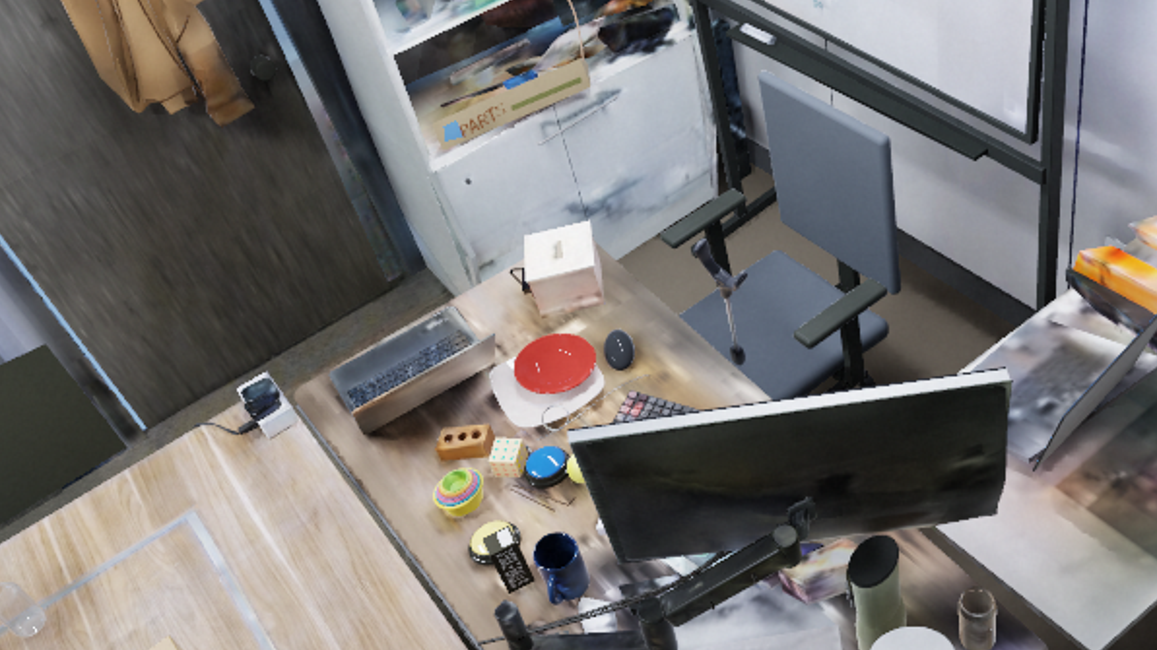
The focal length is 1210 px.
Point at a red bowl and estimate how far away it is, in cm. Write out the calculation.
Pixel: (544, 375)
Opposite edges: (514, 363), (595, 363)
Span in the image = 595 - 514 = 81 px
Real span ≈ 17.5 cm
Depth = focal length * real span / span in the image = 1210 * 17.5 / 81 = 261.4 cm
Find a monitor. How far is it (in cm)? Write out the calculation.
Pixel: (785, 453)
Opposite edges: (592, 500), (1007, 441)
Span in the image = sqrt((1007 - 592)^2 + (500 - 441)^2) = 419 px
Real span ≈ 61.7 cm
Depth = focal length * real span / span in the image = 1210 * 61.7 / 419 = 178.2 cm
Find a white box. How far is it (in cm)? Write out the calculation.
Pixel: (554, 270)
Opposite edges: (545, 231), (565, 314)
Span in the image = sqrt((565 - 545)^2 + (314 - 231)^2) = 85 px
Real span ≈ 18.8 cm
Depth = focal length * real span / span in the image = 1210 * 18.8 / 85 = 267.6 cm
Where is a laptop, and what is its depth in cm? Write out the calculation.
Pixel: (389, 381)
Opposite edges: (345, 404), (473, 333)
Span in the image = sqrt((473 - 345)^2 + (404 - 333)^2) = 146 px
Real span ≈ 30.6 cm
Depth = focal length * real span / span in the image = 1210 * 30.6 / 146 = 253.6 cm
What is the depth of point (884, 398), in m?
1.663
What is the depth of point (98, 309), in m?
3.484
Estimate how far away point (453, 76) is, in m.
3.398
